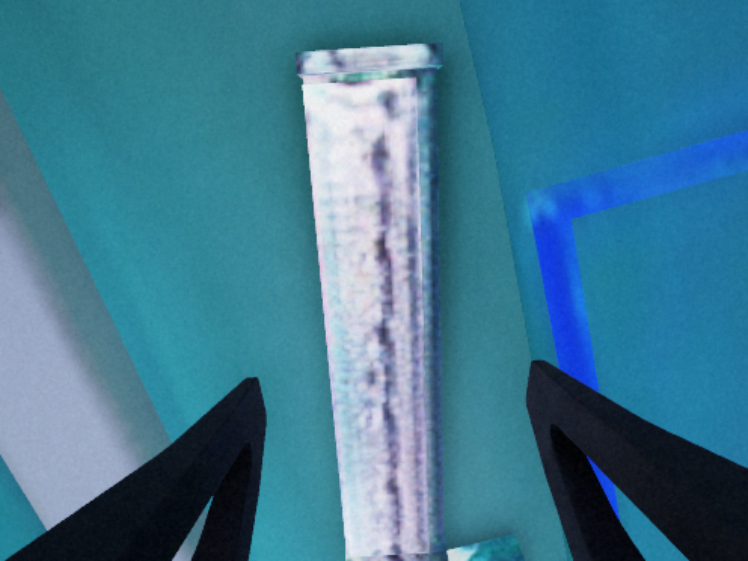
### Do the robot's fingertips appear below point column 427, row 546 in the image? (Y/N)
N

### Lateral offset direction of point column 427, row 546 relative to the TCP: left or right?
right

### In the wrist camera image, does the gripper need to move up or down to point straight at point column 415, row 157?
up

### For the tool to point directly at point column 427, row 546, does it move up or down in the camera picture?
down

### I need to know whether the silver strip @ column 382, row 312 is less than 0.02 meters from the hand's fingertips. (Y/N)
N

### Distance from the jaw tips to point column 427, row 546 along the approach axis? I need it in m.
0.015

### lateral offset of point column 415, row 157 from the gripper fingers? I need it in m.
0.008 right

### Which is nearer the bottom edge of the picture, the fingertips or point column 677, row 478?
point column 677, row 478

